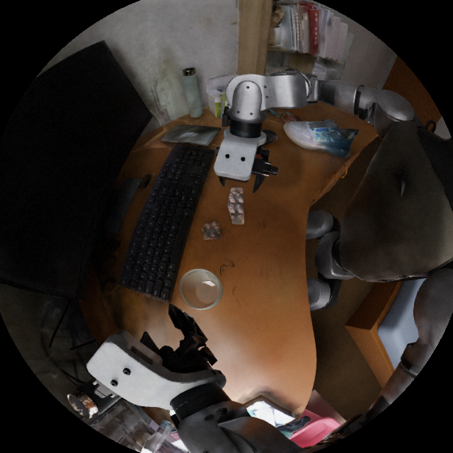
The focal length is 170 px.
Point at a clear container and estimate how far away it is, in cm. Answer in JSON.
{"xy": [202, 289], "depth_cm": 33.9}
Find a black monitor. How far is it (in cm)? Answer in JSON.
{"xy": [77, 160], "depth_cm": 21.2}
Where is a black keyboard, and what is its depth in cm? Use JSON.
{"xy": [163, 252], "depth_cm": 34.9}
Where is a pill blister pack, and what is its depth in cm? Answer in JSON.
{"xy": [236, 218], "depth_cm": 39.5}
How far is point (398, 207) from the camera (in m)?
0.116
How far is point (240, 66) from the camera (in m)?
0.445
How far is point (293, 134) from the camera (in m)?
0.470
